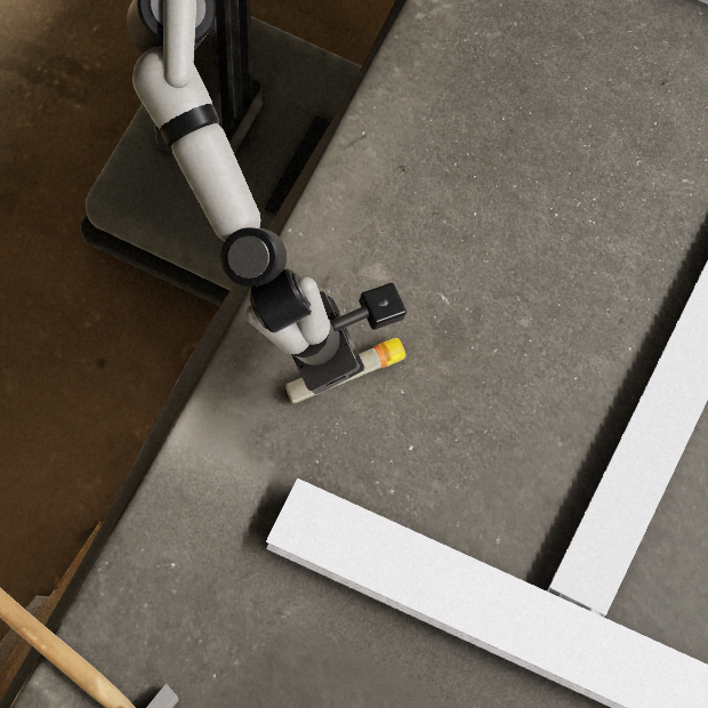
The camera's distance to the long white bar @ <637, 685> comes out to 2.33 m.
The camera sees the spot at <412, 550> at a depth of 2.37 m.
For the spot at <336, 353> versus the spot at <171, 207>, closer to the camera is the spot at <336, 353>.
